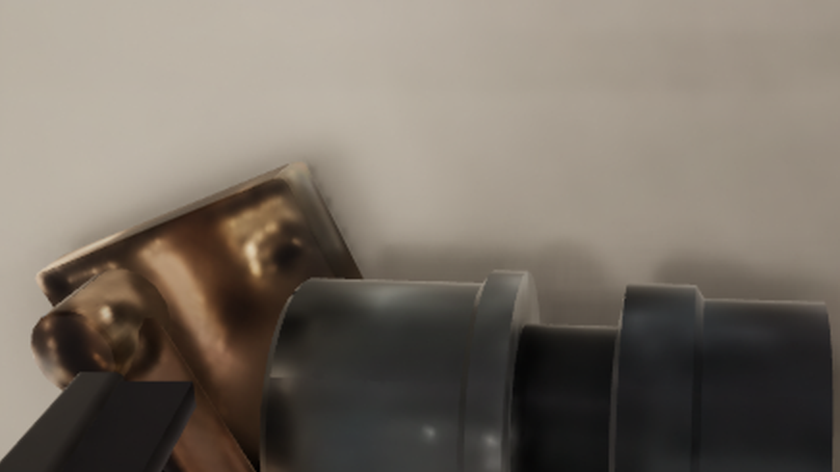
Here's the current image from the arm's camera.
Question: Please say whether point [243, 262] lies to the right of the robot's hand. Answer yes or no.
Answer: no

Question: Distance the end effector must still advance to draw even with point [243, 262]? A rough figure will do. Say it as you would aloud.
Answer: two centimetres

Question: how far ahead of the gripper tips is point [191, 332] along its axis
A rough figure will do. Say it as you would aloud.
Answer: two centimetres

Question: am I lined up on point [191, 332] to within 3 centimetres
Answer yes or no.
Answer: no

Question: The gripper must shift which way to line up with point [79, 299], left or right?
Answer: left

